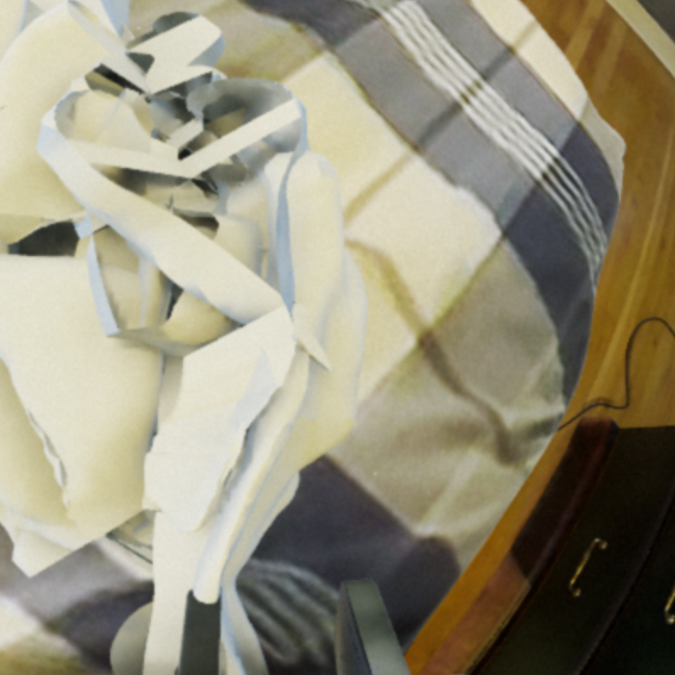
The depth of point (180, 21) is 136 mm.
The white cloth at pixel (26, 177) appears at a camera distance of 93 mm.
Taking depth into account, point (446, 48) and the white cloth at pixel (26, 177) are 314 mm apart.
